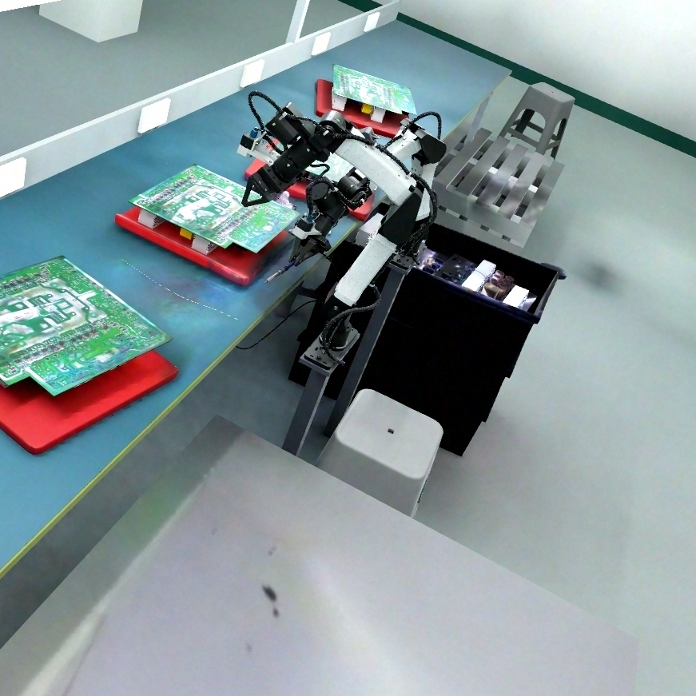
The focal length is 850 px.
What's the range from the camera to the spot at pixel 362,350 (m)? Digits only. 2.77
What's the camera depth reading for the spot at pixel 73,335 (m)? Digits only. 1.66
Find the depth of the green circuit board at 199,200. (in m) Digits only. 2.25
